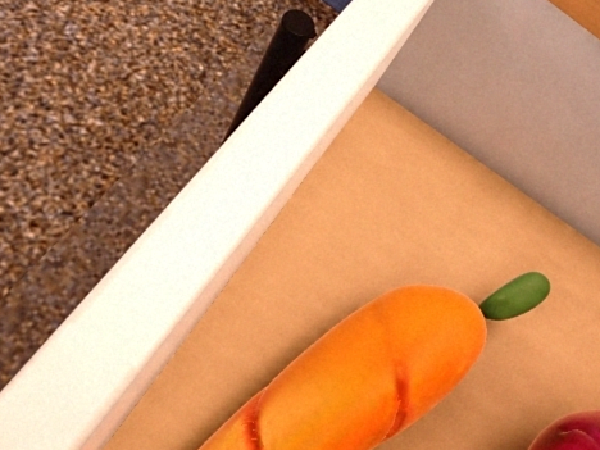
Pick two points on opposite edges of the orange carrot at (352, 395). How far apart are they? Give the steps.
True span ≈ 2.6 cm
Endpoints: (312, 345), (388, 439)
Span in pixels = √((388 - 312)² + (439 - 345)²) = 121 px
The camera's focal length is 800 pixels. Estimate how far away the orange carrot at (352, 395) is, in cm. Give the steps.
Distance = focal length · true span / span in pixels = 800 · 2.6 / 121 = 17.2 cm
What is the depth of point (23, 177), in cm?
64.8
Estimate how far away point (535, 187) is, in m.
0.249
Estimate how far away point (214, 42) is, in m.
0.795
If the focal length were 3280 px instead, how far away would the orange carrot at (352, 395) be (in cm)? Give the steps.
Distance = focal length · true span / span in pixels = 3280 · 2.6 / 121 = 70.5 cm
